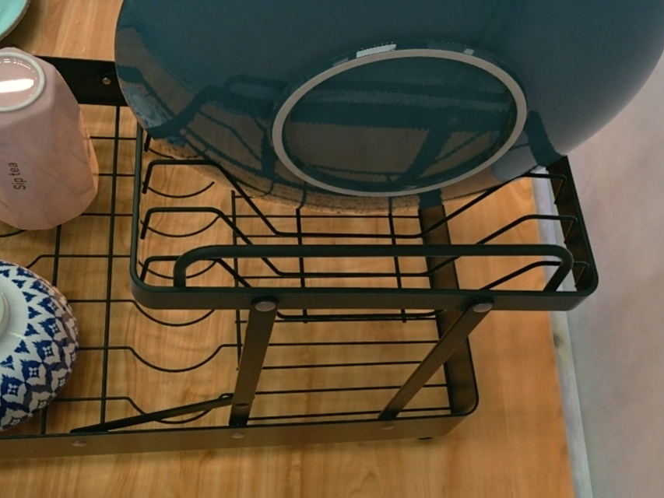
- please estimate depth for the black dish rack at (455, 313)
Answer in inches. Leave out the unit.
= 20.7
- I want to know how far the black dish rack at (455, 313) is from pixel (117, 482). Answer in inches. Leave out the unit.
= 10.0
- Could you estimate how far pixel (75, 283) is from the camera? Answer in inches. Leave out the unit.
= 21.8
- Is pixel (20, 111) in front of pixel (330, 334), as seen from the camera? Reply YES or NO.
= YES
- How much distance separates the camera from pixel (8, 99)? Answer in inches. Leave out the unit.
= 18.0
